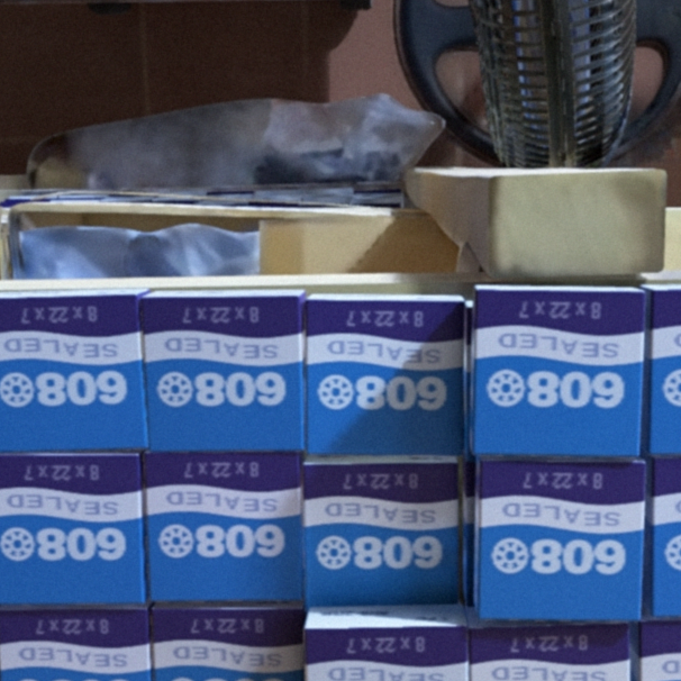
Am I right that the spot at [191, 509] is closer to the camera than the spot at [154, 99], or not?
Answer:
Yes
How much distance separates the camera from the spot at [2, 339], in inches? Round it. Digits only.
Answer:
10
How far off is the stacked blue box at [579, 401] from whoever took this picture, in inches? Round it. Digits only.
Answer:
9
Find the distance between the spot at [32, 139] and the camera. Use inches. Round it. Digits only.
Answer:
71
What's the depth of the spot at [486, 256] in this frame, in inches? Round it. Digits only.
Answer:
11
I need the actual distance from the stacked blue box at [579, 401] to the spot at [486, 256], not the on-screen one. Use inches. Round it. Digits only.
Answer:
2
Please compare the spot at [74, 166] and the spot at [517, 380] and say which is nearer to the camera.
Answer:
spot at [517, 380]
